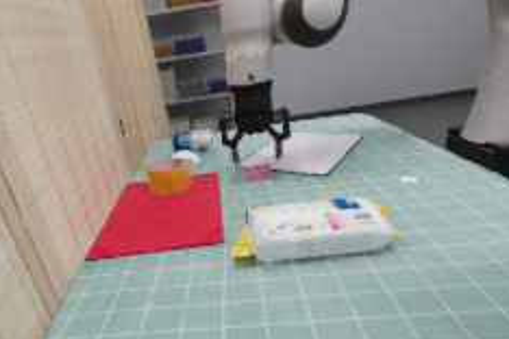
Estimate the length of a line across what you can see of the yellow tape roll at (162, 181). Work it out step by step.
Actual size ~ 8.8 cm
Opposite edges: (148, 179), (188, 171)
Size in pixels = sqrt((188 - 148)**2 + (179 - 171)**2) = 41 px
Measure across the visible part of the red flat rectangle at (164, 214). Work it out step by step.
Actual size ~ 22.6 cm
Opposite edges: (104, 223), (221, 207)
Size in pixels = sqrt((221 - 104)**2 + (223 - 207)**2) = 118 px
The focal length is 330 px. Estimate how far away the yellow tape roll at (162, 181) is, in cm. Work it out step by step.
Depth = focal length * actual size / size in pixels = 330 * 8.8 / 41 = 70.8 cm
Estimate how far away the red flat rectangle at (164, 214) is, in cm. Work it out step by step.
Depth = focal length * actual size / size in pixels = 330 * 22.6 / 118 = 63.2 cm
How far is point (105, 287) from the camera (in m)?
0.464
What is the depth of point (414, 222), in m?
0.498
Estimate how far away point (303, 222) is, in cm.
45.4
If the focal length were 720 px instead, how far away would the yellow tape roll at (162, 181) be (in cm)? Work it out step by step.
Depth = focal length * actual size / size in pixels = 720 * 8.8 / 41 = 154.5 cm
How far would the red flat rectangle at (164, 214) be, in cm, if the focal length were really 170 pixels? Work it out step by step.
Depth = focal length * actual size / size in pixels = 170 * 22.6 / 118 = 32.6 cm
